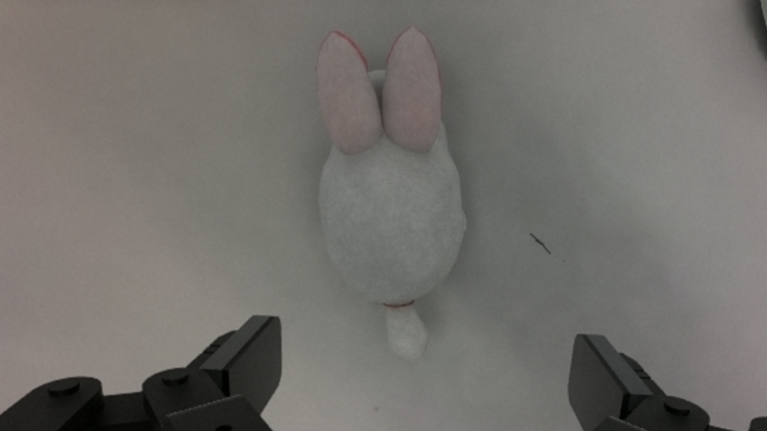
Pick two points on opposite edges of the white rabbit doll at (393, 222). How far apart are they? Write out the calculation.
True span ≈ 15.5 cm
Edges: (376, 70), (409, 362)
Span in the image = √((409 − 376)² + (362 − 70)²) = 294 px
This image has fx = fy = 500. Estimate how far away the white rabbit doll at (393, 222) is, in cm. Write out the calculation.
Distance from the camera = focal length × true span ÷ span in the image = 500 × 15.5 ÷ 294 = 26.4 cm
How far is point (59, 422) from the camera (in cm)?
8.4
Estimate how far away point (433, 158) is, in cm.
24.6
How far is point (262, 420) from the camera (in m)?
0.079
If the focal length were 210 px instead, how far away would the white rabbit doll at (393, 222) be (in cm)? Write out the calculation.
Distance from the camera = focal length × true span ÷ span in the image = 210 × 15.5 ÷ 294 = 11.1 cm
